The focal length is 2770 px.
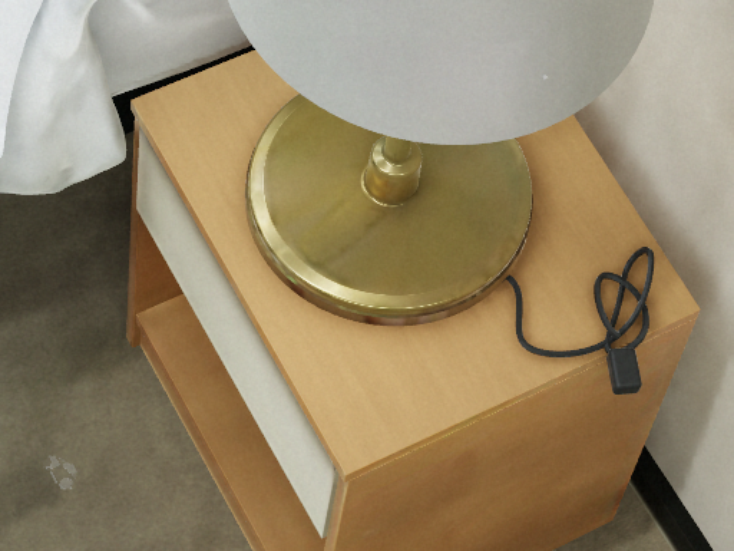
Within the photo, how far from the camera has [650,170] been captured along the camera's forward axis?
2.48m

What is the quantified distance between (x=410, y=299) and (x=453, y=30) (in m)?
0.44

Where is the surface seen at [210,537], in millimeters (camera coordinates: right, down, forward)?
(-153, 255, 2699)

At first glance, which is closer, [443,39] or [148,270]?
[443,39]

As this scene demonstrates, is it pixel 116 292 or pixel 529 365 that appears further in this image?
pixel 116 292

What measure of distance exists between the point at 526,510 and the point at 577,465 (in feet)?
0.23

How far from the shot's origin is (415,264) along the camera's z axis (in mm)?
2323

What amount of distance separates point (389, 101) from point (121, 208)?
3.085 feet

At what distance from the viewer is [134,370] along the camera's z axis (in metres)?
2.78

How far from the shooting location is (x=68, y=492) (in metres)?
2.71

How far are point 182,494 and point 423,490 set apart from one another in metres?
0.41

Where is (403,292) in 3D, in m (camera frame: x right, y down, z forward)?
(0.030, 0.014, 2.310)

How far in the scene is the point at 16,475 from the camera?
2.71 meters

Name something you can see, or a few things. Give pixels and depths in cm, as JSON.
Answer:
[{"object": "black power cord", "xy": [625, 379], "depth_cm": 230.4}, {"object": "nightstand drawer", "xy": [288, 445], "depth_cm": 238.0}]

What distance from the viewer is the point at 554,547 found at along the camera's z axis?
2719 millimetres

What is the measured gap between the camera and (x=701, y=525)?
8.823ft

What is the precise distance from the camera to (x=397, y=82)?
1.96 meters

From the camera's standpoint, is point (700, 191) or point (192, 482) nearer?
point (700, 191)
